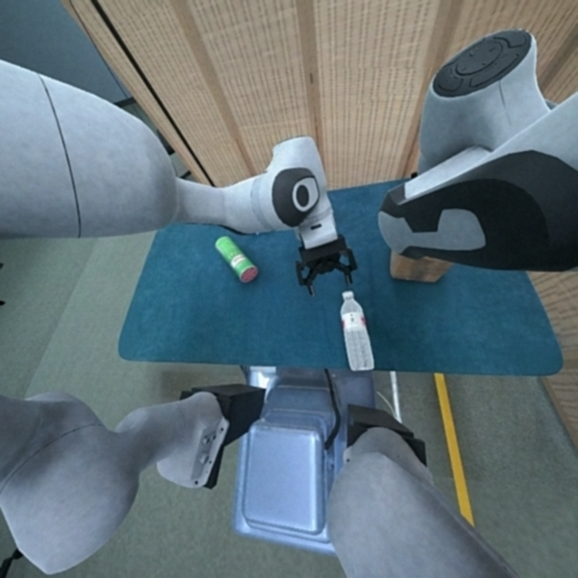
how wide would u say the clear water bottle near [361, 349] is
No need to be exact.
6 cm
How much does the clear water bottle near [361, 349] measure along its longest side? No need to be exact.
20 cm
